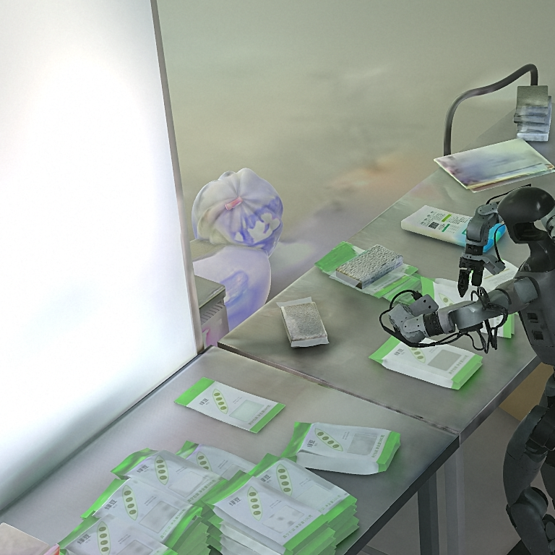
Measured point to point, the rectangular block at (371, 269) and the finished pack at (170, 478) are 3.7 ft apart.
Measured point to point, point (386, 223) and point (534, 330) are 3.1 ft apart.
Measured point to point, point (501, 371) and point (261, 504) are 2.9 ft apart.
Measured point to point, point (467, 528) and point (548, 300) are 3.6 ft apart.
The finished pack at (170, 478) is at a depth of 11.2 ft.
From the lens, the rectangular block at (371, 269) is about 14.1 ft away.
